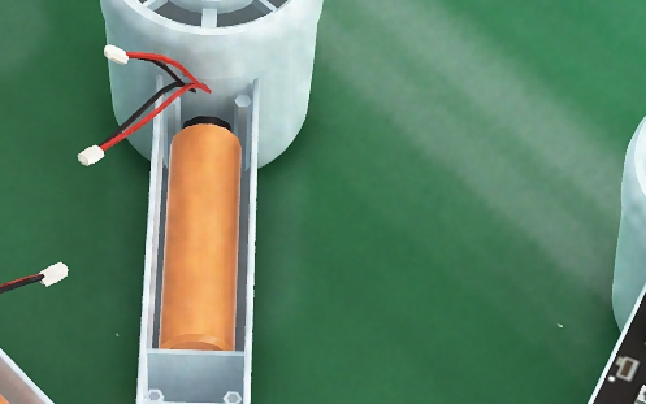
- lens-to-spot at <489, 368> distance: 627 millimeters
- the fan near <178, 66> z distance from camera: 615 millimeters
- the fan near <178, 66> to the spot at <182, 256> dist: 48 millimeters
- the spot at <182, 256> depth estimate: 601 millimeters
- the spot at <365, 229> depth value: 657 millimeters
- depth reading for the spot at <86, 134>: 675 millimeters
